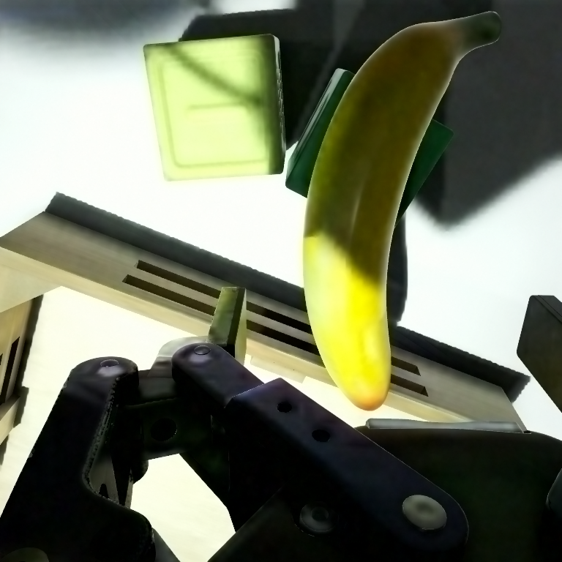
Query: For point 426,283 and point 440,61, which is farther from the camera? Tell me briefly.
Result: My answer is point 426,283.
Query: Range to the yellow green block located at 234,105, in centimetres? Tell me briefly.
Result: I'd say 21.2 cm.
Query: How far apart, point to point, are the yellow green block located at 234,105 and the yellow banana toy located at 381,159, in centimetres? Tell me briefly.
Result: Estimated: 6.9 cm.
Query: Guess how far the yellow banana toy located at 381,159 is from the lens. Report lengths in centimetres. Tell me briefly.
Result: Looks like 18.2 cm.
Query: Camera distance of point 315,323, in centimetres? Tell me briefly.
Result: About 22.2 cm from the camera.
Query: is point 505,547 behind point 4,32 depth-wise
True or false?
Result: false
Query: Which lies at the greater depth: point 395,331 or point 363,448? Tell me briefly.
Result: The more distant is point 395,331.
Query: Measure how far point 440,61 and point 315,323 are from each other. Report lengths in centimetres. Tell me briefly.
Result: Around 11.3 cm.
